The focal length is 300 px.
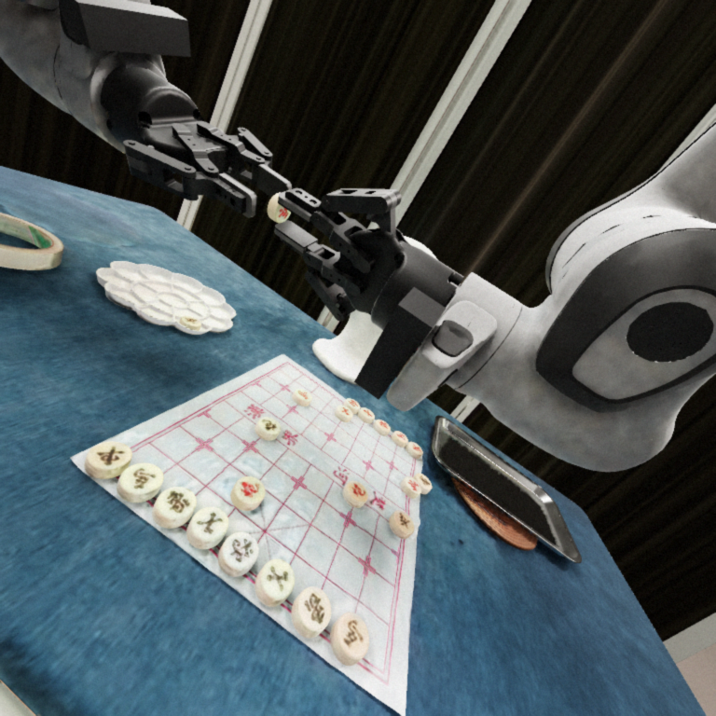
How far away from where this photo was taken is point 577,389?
0.19 m

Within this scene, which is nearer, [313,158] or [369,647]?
[369,647]

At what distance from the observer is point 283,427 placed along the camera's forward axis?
0.34m

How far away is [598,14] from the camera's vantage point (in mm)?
526

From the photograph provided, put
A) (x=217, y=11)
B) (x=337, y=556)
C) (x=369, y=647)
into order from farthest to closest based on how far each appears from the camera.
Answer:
(x=217, y=11) → (x=337, y=556) → (x=369, y=647)

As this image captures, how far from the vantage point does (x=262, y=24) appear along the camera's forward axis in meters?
0.70

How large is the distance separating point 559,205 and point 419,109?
0.35 metres

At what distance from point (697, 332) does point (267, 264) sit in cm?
80.6

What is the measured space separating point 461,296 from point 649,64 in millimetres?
726

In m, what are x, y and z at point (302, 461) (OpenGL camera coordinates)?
(-0.057, -0.106, -0.312)

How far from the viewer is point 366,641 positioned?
196 mm

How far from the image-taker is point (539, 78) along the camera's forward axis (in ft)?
1.85

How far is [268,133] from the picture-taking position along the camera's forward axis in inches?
29.37

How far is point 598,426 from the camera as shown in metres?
0.21

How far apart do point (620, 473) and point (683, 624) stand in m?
0.32

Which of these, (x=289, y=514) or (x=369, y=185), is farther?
(x=369, y=185)

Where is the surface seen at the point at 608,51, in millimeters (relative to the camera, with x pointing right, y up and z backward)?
(446, 546, -542)
